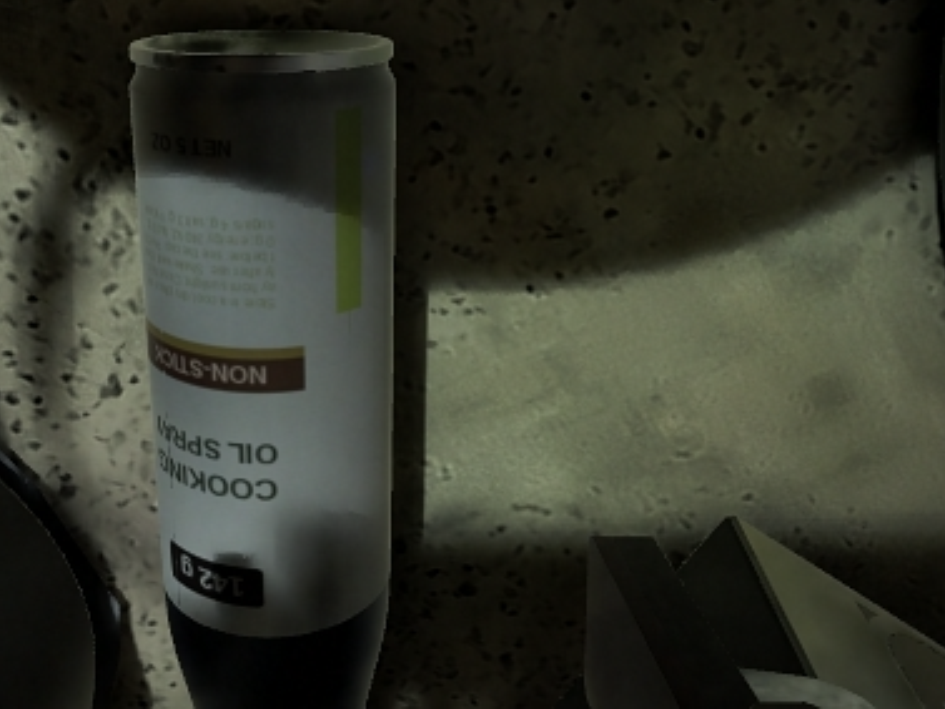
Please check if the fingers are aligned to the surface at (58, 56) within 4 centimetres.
No.
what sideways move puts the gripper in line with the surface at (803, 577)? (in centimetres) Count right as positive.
10
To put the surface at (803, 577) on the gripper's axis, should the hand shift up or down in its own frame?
down
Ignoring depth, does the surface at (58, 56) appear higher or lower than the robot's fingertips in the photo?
Higher.
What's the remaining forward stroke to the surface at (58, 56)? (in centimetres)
11
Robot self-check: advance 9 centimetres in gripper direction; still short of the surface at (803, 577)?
No.
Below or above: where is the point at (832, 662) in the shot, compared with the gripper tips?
Below.
